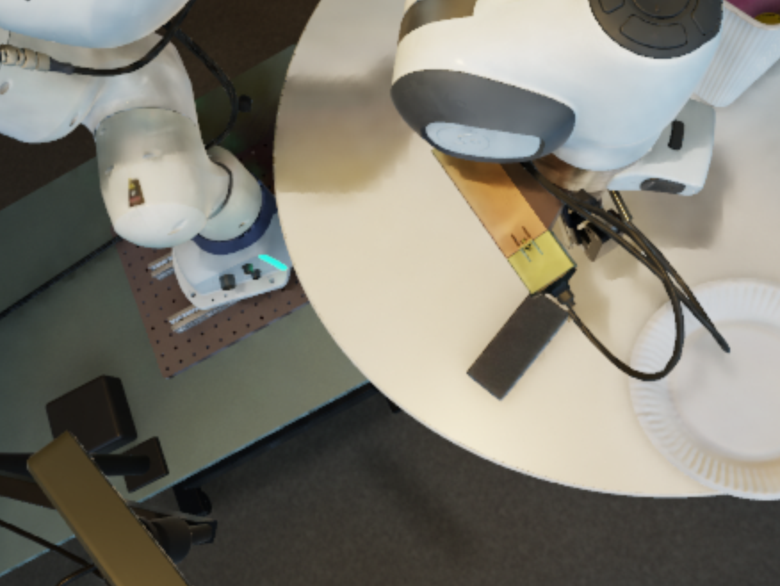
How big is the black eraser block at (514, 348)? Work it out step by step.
Physical size ≈ 12.5 cm
Edge pixels: (483, 388), (552, 301)
Size in the image = √((552 − 483)² + (388 − 301)²) = 111 px
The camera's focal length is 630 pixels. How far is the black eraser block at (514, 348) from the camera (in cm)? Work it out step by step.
Distance = focal length × physical size ÷ size in the image = 630 × 12.5 ÷ 111 = 70.9 cm
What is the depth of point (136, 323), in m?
1.073
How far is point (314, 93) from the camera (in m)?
0.876
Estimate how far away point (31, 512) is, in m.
1.023
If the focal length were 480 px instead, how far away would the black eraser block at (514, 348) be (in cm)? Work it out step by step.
Distance = focal length × physical size ÷ size in the image = 480 × 12.5 ÷ 111 = 54.1 cm
